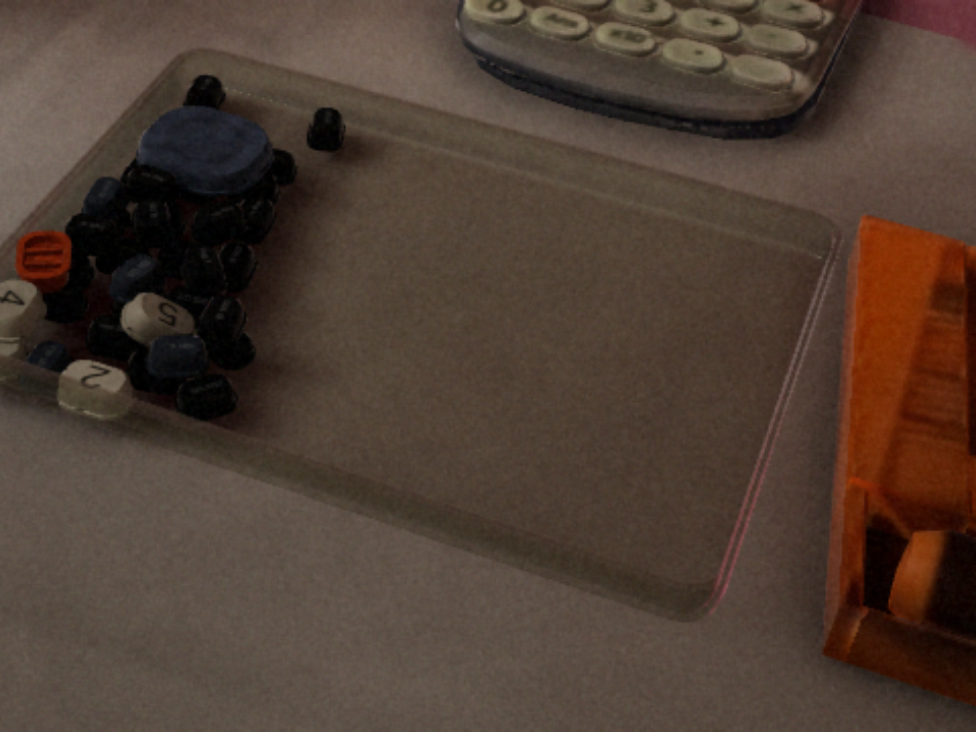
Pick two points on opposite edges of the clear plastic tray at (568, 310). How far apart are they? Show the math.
True span ≈ 12.6 cm
Opposite edges: (55, 186), (780, 428)
Span in pixels = √((780 - 55)² + (428 - 186)²) = 764 px
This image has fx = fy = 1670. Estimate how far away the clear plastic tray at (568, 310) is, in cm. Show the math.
Distance from the camera = focal length · true span / span in pixels = 1670 · 12.6 / 764 = 27.5 cm
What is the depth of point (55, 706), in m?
0.22
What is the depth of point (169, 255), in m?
0.27
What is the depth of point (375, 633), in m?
0.23
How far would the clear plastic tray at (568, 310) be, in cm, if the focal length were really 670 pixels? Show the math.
Distance from the camera = focal length · true span / span in pixels = 670 · 12.6 / 764 = 11.0 cm
